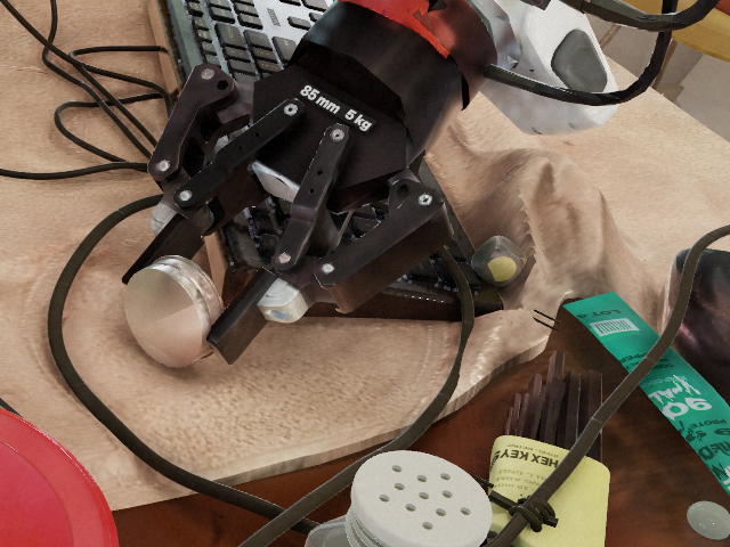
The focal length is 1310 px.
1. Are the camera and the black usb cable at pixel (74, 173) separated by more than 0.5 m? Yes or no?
Yes
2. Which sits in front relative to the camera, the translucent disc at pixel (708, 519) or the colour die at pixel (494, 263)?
The translucent disc
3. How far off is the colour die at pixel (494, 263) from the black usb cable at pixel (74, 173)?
0.213 m
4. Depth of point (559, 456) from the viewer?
0.518 m
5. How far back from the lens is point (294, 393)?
0.545 m
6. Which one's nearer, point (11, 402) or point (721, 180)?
Point (11, 402)
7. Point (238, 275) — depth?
0.581 m
